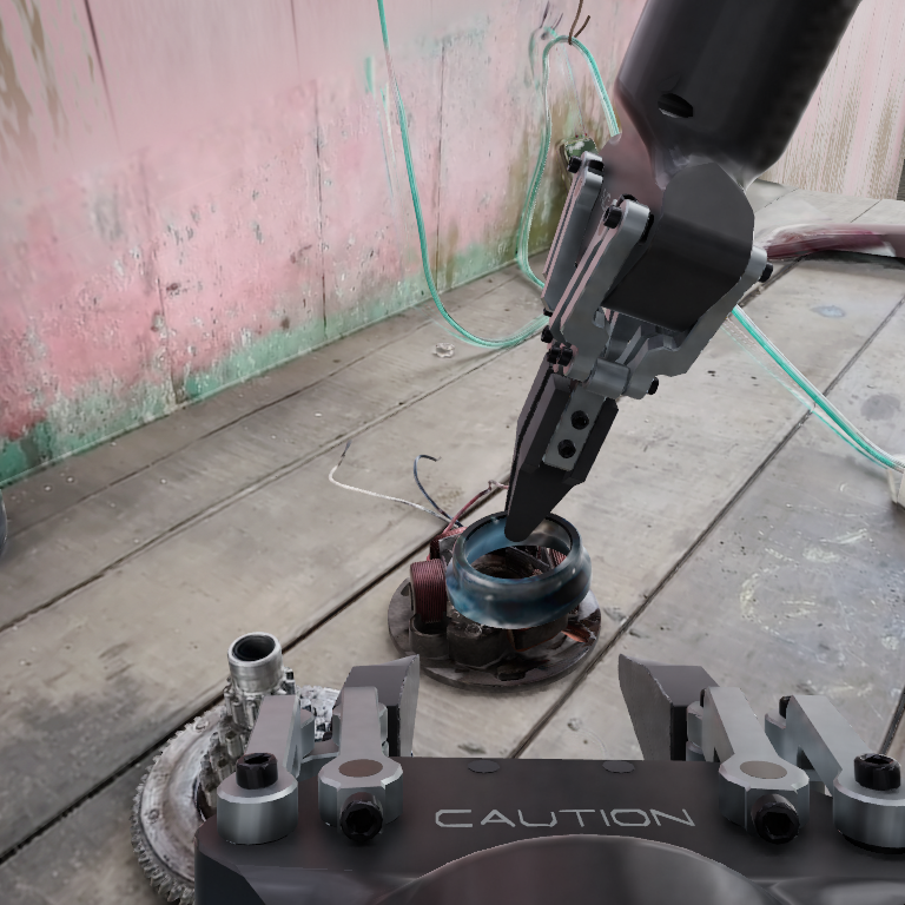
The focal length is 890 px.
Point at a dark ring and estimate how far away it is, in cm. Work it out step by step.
Location: (507, 599)
Edge pixels: (446, 569), (591, 569)
Span in pixels = 591 - 446 = 145 px
Actual span: about 4.6 cm
Depth = focal length * actual span / span in pixels = 890 * 4.6 / 145 = 28.2 cm
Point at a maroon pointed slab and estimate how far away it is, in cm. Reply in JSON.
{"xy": [885, 233], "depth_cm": 110.0}
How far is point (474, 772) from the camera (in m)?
0.129
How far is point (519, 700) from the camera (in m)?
0.445
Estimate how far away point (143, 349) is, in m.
0.704
